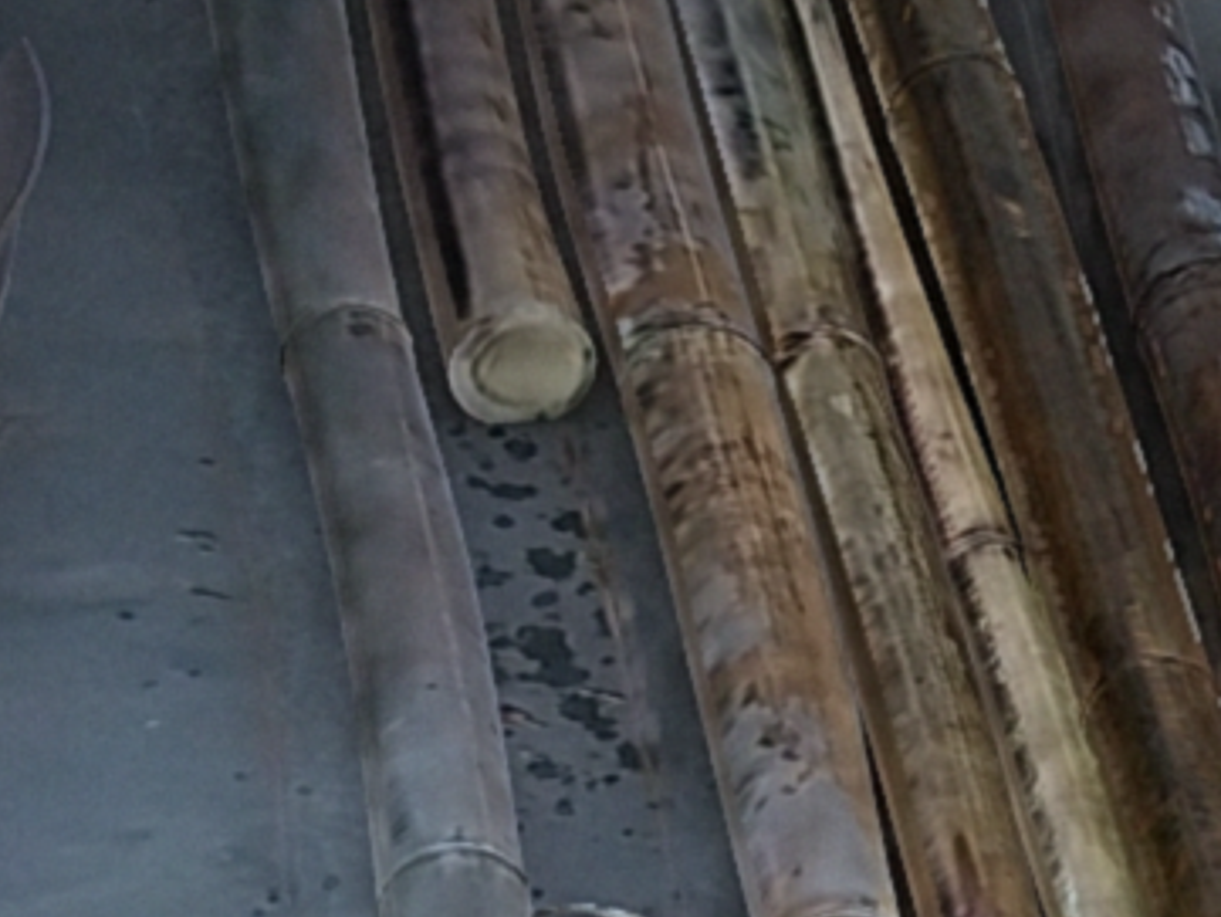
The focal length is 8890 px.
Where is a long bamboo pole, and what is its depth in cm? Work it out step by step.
Position in the image: (698, 387)
Endpoints: (707, 743), (855, 704)
Apparent span = √((855 - 707)² + (743 - 704)²) = 153 px
Physical span ≈ 7.8 cm
Distance from the camera = focal length × physical span / apparent span = 8890 × 7.8 / 153 = 453.2 cm
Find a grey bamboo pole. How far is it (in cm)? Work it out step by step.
Position in the image: (285, 123)
Endpoints: (358, 731), (496, 706)
Apparent span = √((496 - 358)² + (731 - 706)²) = 140 px
Physical span ≈ 7.2 cm
Distance from the camera = focal length × physical span / apparent span = 8890 × 7.2 / 140 = 457.2 cm
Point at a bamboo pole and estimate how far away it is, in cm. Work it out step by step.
Position in the image: (918, 627)
Endpoints: (879, 776), (997, 741)
Apparent span = √((997 - 879)² + (776 - 741)²) = 123 px
Physical span ≈ 6.2 cm
Distance from the camera = focal length × physical span / apparent span = 8890 × 6.2 / 123 = 448.1 cm
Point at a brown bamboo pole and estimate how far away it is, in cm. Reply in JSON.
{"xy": [1097, 543], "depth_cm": 458.5}
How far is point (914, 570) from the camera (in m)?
4.603
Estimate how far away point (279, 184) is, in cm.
489.7
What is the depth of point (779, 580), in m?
4.576
